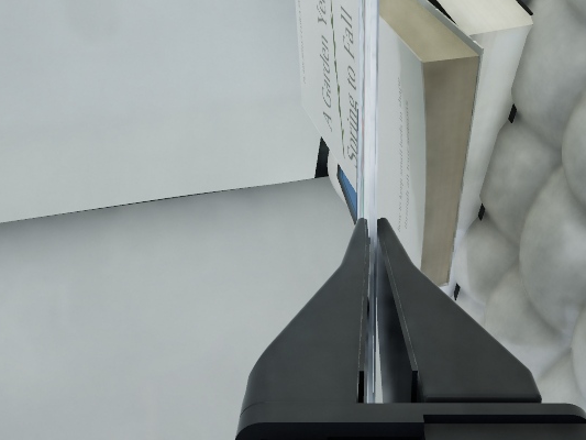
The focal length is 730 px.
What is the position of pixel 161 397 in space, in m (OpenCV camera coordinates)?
(-0.108, 0.145, 0.612)

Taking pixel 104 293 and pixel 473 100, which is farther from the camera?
pixel 104 293

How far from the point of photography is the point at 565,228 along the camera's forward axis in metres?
0.34

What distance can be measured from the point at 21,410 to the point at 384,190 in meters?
0.37

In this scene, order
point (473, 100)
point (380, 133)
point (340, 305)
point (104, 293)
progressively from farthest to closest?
point (104, 293) > point (380, 133) > point (473, 100) > point (340, 305)

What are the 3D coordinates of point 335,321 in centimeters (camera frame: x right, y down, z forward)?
(0.9, 2.1, 14.9)

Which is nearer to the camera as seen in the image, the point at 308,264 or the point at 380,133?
the point at 380,133

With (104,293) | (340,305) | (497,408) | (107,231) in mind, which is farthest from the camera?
(107,231)

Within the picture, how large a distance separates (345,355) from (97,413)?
507 mm

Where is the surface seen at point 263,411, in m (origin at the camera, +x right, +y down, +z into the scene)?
(-0.005, 0.032, 0.124)

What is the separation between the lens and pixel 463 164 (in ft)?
1.11

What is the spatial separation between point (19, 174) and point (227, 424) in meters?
0.28

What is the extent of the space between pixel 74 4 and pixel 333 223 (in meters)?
0.33

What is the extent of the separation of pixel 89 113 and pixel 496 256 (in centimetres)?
35.9

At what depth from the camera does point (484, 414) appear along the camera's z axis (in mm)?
121

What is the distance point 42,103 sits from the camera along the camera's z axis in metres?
0.59

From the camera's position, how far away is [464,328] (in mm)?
145

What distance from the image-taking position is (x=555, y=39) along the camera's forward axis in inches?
12.68

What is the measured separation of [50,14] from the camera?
0.53 m

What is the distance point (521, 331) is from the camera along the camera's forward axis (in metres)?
0.39

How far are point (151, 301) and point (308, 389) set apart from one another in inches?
21.93

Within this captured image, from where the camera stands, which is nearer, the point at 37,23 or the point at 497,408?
the point at 497,408

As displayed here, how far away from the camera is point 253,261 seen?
0.71m
